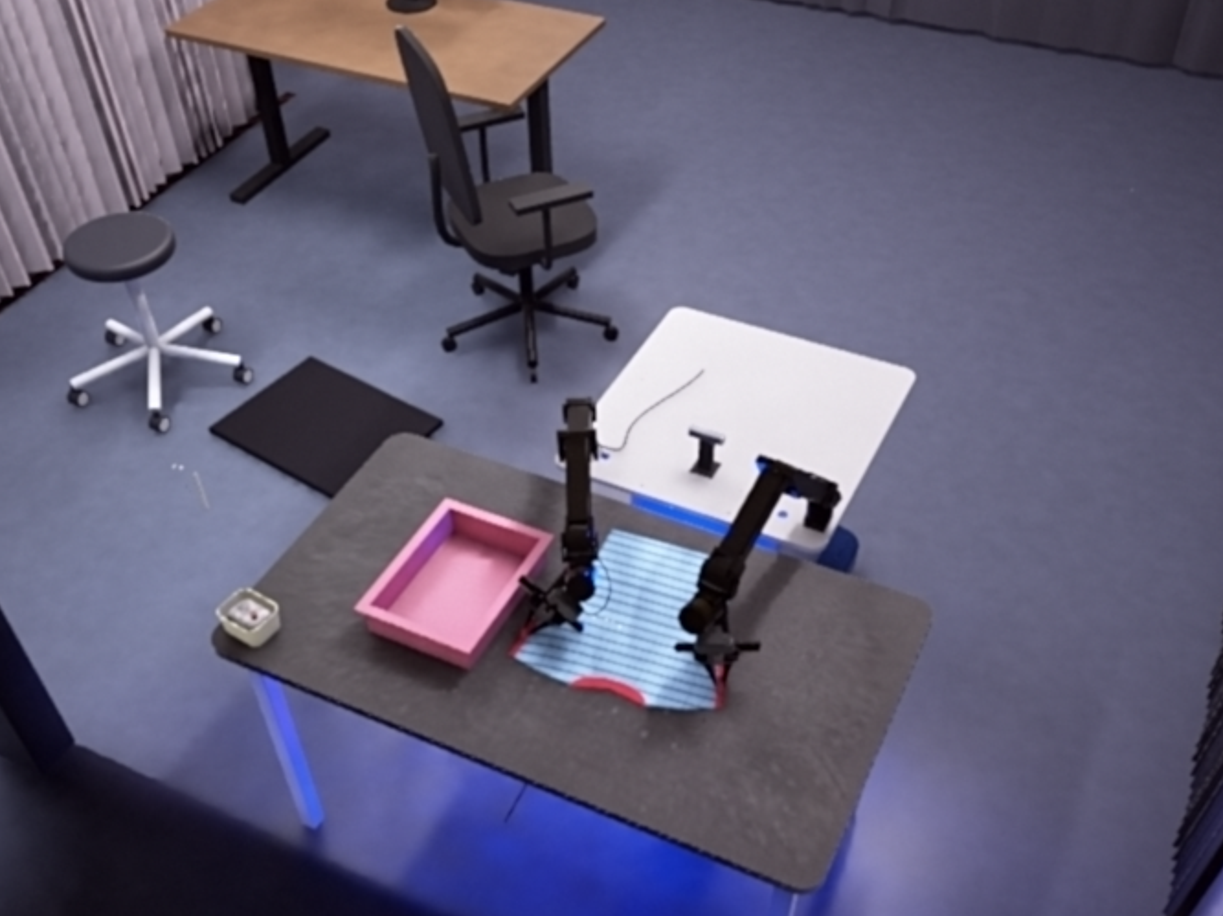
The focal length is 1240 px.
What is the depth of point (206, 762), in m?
3.322
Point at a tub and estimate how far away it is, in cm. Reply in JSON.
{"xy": [434, 601], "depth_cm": 267.7}
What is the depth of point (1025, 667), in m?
3.473
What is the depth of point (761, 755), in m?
2.393
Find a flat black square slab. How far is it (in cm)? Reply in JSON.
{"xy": [335, 474], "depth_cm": 403.5}
